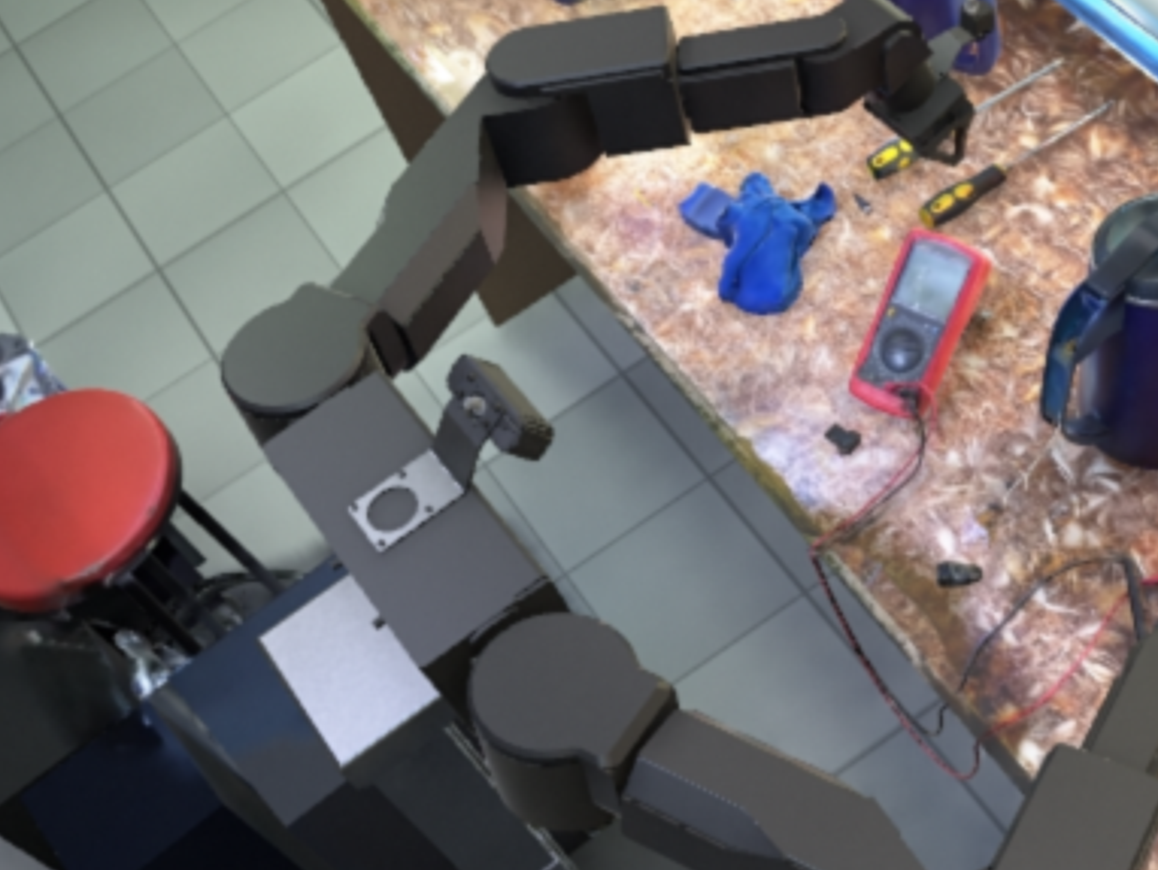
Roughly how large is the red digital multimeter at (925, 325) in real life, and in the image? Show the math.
Physical size ≈ 17.4 cm
Endpoints: (890, 414), (958, 242)
Size in the image = √((958 − 890)² + (414 − 242)²) = 185 px
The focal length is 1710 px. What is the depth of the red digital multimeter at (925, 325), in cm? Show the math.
Distance = focal length × physical size / size in the image = 1710 × 17.4 / 185 = 160.8 cm
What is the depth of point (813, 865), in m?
1.093
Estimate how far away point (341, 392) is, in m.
1.331
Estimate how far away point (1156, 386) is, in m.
1.502
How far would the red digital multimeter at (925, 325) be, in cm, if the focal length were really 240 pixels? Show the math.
Distance = focal length × physical size / size in the image = 240 × 17.4 / 185 = 22.6 cm
